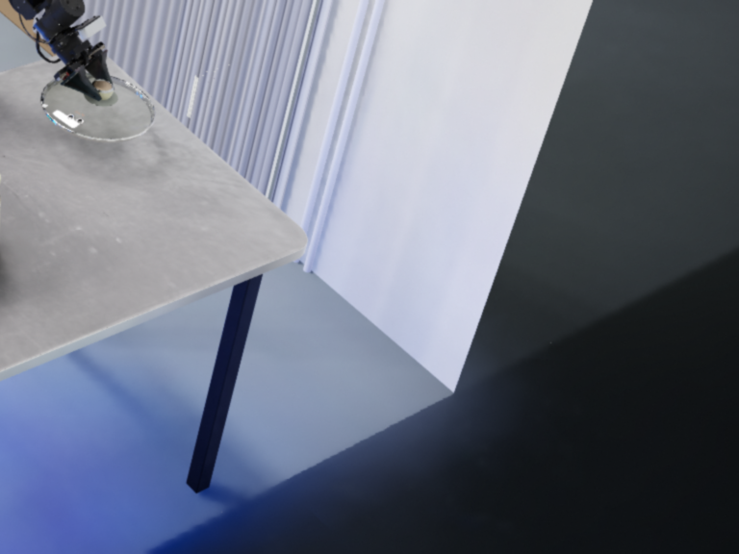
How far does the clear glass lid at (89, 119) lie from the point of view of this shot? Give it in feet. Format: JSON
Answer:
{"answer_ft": 12.1}
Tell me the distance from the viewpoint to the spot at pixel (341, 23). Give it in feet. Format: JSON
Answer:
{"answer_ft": 14.7}
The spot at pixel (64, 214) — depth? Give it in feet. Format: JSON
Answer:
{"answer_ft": 11.7}
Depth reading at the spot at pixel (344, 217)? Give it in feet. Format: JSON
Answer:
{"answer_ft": 15.4}
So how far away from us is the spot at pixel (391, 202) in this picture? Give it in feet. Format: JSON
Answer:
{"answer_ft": 14.9}
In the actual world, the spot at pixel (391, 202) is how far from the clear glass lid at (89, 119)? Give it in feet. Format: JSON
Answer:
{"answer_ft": 3.5}
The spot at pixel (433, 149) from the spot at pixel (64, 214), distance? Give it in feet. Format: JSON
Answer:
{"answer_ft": 3.7}
